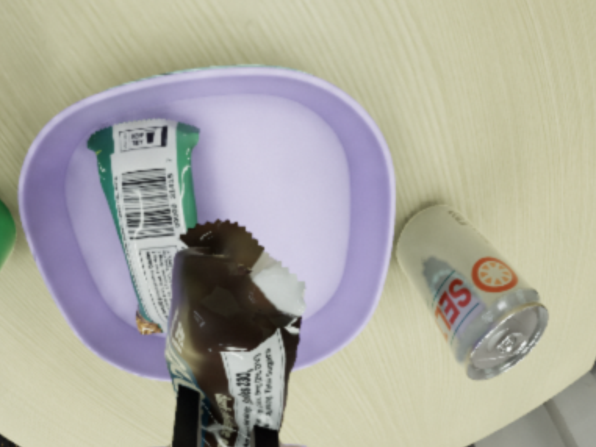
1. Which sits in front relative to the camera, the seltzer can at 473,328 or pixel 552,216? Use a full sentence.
Measured from the camera, the closer of the seltzer can at 473,328 and pixel 552,216 is the seltzer can at 473,328.
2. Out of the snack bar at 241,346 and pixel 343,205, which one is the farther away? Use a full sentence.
Between the snack bar at 241,346 and pixel 343,205, the one lying at greater depth is pixel 343,205.
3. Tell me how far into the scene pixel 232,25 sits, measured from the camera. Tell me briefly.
From the lens, pixel 232,25 is about 15.8 centimeters away.
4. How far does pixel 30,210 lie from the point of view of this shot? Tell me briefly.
Looking through the camera, pixel 30,210 is about 13.3 centimeters away.
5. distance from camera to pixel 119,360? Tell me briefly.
Along the camera's viewing axis, pixel 119,360 is 19.2 centimeters out.
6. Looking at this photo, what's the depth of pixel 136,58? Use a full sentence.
From where the picture was taken, pixel 136,58 is about 15.6 centimeters away.
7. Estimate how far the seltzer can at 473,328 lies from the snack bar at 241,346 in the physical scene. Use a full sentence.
Going straight from the snack bar at 241,346 to the seltzer can at 473,328 covers 13.5 centimeters.
